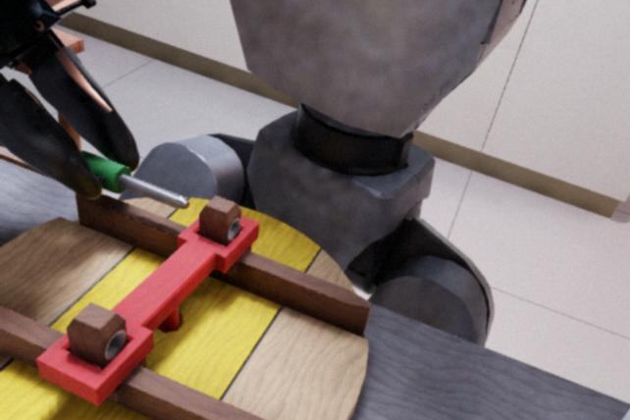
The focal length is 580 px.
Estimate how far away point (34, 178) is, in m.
0.360
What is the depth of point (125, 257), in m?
0.310
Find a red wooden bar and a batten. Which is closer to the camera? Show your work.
Red wooden bar: at (152, 299), depth ≈ 25.5 cm
Batten: at (338, 310), depth ≈ 29.7 cm
Compare the depths: 25.5 < 29.7
Answer: red wooden bar
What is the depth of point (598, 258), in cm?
167.4
